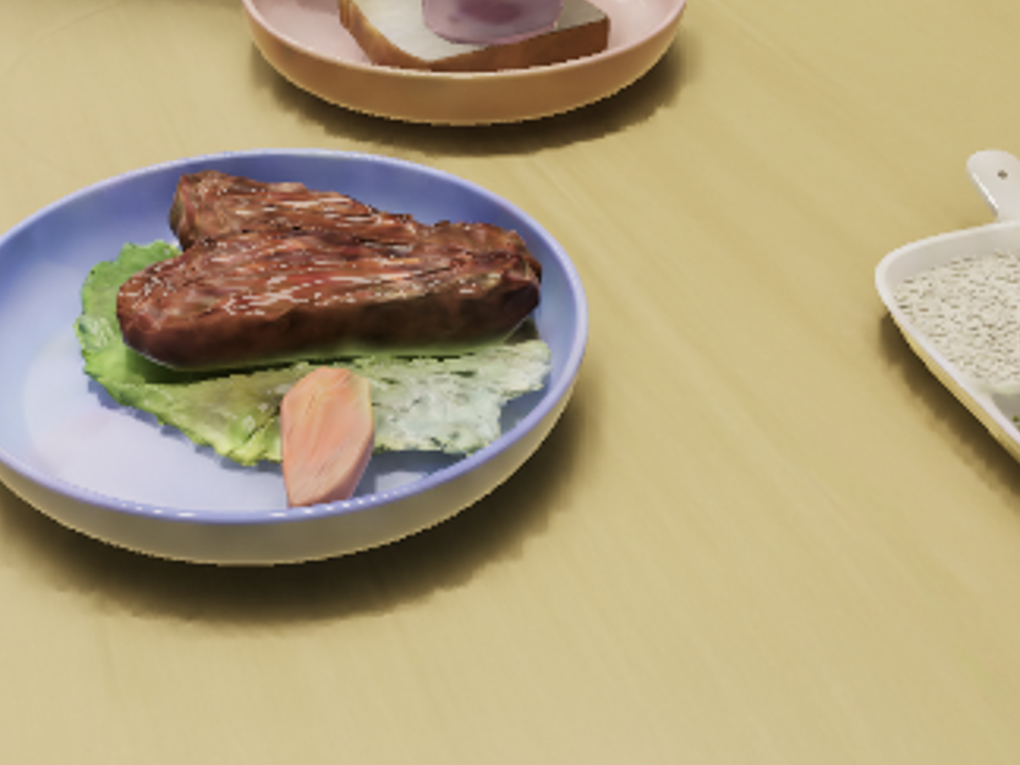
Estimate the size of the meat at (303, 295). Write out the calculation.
Actual size ≈ 13.9 cm
Endpoints: (116, 308), (537, 281)
Apparent size = √((537 - 116)² + (308 - 281)²) = 422 px
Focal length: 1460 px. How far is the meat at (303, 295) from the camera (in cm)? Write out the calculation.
Depth = focal length × actual size / apparent size = 1460 × 13.9 / 422 = 48.1 cm
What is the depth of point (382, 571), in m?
0.431
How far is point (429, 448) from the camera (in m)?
0.451
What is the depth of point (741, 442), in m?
0.471
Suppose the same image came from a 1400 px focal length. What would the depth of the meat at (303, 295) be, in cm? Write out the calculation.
Depth = focal length × actual size / apparent size = 1400 × 13.9 / 422 = 46.1 cm
